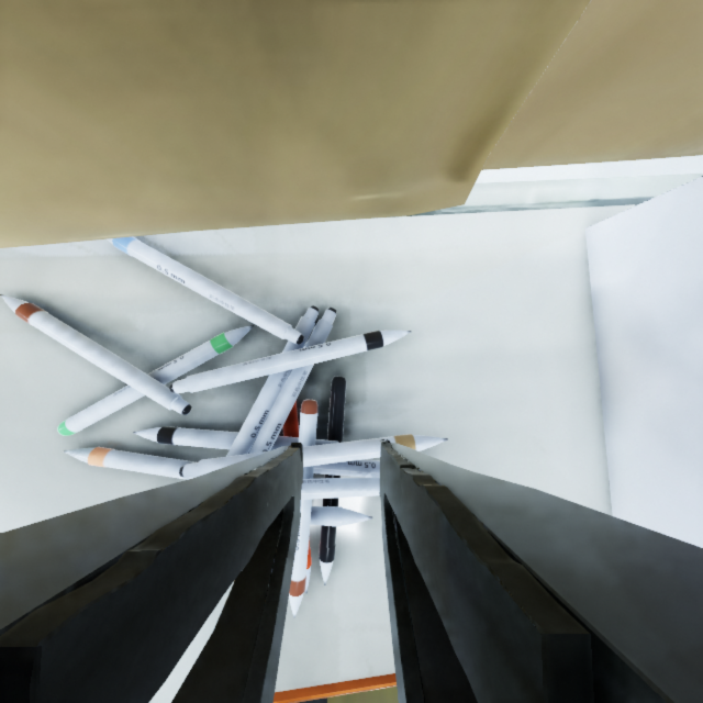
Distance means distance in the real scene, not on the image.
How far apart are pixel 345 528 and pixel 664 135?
0.249 metres

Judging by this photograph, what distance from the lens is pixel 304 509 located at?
164 mm

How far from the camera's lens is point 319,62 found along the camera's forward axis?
0.233 ft

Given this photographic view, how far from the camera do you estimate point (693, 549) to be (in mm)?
22

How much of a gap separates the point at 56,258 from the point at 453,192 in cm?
22.5

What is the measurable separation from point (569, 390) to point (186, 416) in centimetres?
25.2

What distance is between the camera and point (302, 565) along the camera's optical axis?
166mm

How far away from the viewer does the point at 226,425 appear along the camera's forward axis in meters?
0.187

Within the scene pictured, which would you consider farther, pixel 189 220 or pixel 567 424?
pixel 567 424

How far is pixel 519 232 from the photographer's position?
19.7 centimetres

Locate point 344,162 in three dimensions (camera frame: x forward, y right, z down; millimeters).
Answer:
(109, -3, -69)

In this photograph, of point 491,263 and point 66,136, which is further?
point 491,263

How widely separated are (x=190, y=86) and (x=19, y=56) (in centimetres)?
3.4

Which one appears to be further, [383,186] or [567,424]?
[567,424]

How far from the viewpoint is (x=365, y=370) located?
192mm

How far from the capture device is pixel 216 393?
7.33 inches

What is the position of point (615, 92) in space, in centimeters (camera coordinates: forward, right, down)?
(9.1, 8.1, -7.9)
